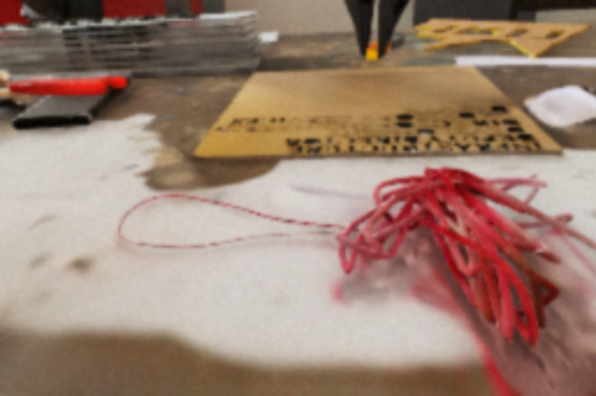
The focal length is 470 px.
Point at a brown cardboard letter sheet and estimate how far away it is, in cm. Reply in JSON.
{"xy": [330, 105], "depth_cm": 48.6}
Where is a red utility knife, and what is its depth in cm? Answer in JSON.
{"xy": [112, 84], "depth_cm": 55.2}
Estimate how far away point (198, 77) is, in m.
0.653
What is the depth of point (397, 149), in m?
0.374
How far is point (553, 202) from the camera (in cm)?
29.7
